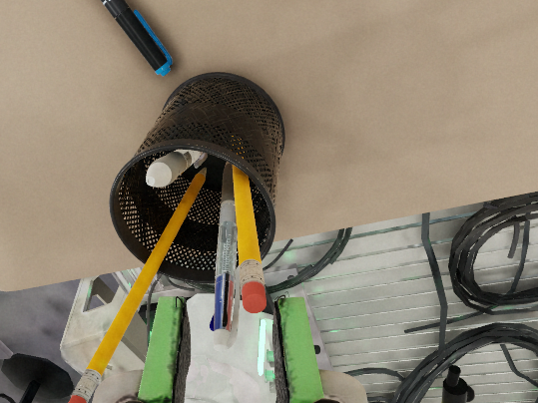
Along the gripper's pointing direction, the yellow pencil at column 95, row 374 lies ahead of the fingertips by 2cm.
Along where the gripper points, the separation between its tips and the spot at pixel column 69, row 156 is 20cm.
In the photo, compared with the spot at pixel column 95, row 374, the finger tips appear higher.
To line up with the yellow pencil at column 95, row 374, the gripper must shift left.
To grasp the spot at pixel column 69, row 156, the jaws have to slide left.
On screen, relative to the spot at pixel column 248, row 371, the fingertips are higher.
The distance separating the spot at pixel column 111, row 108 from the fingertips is 21cm.
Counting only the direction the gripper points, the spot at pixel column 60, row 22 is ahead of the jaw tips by 19cm.
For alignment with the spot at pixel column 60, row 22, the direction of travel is left.
